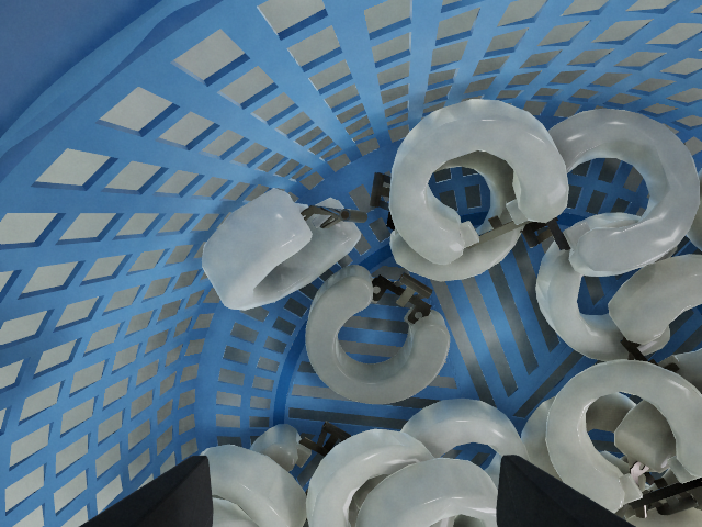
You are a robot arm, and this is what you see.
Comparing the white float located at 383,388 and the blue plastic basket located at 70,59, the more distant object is the white float.
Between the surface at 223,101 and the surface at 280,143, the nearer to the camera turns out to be the surface at 223,101.
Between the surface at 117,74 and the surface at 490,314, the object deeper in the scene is the surface at 490,314.
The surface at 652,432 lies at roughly 14.0 centimeters from the camera.
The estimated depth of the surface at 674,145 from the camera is 12.6 centimeters.
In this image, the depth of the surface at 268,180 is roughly 12.4 centimeters.
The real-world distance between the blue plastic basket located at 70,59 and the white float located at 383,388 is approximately 12.1 centimeters.
